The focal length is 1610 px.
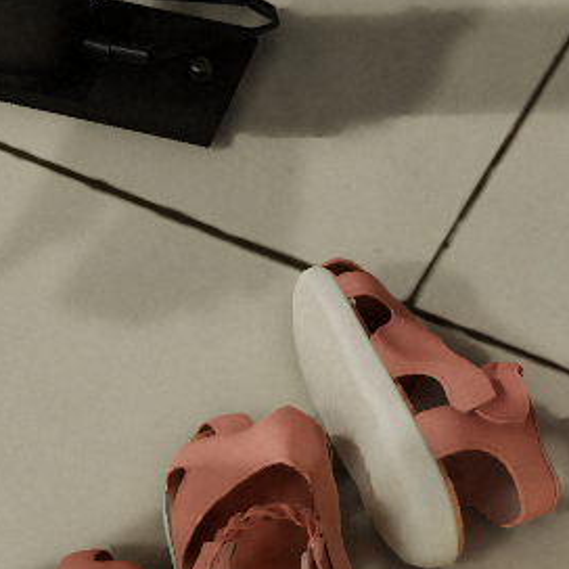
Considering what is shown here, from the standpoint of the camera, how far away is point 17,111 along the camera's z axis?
31.54 inches

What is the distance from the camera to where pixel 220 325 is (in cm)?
71.8

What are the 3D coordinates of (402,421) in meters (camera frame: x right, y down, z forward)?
(0.046, 0.053, 0.617)

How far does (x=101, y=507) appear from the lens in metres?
0.66

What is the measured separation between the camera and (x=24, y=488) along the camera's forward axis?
2.201ft

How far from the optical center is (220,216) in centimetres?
75.7

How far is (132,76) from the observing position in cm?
79.9

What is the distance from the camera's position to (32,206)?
2.507 feet

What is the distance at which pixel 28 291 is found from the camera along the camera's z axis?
733mm

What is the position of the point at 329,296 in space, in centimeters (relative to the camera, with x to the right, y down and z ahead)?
(1.8, 0.5, 64.5)

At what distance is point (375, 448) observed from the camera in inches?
24.70
